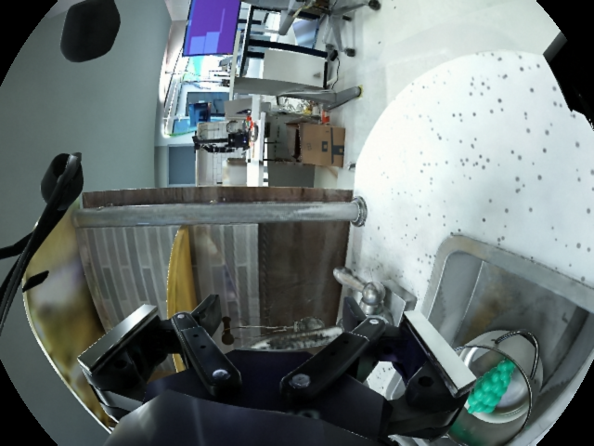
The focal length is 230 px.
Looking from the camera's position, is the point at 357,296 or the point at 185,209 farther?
the point at 357,296

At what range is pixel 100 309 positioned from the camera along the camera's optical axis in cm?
23.2

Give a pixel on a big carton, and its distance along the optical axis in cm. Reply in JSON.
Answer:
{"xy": [316, 146], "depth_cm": 137.9}

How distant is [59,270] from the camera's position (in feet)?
0.521

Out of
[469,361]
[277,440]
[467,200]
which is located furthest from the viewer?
[469,361]

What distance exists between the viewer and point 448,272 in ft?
0.584

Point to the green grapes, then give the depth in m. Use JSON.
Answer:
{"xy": [487, 384], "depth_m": 0.124}

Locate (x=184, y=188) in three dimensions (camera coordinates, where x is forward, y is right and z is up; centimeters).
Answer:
(26.2, -14.4, 4.5)

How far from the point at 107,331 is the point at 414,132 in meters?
0.512

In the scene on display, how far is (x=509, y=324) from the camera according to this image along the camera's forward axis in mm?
142

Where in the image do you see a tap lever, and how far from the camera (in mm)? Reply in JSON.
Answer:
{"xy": [370, 295], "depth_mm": 212}

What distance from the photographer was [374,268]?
0.287m

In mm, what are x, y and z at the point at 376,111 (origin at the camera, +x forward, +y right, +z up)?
(1078, 435, 614)

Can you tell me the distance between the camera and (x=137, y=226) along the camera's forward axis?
230 millimetres

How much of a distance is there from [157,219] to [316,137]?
50.72 inches

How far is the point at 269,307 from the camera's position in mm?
341

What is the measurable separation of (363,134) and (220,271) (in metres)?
1.215

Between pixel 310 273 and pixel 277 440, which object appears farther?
pixel 310 273

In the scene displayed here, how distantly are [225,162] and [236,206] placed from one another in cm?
171.8

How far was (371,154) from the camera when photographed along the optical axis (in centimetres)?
28.6
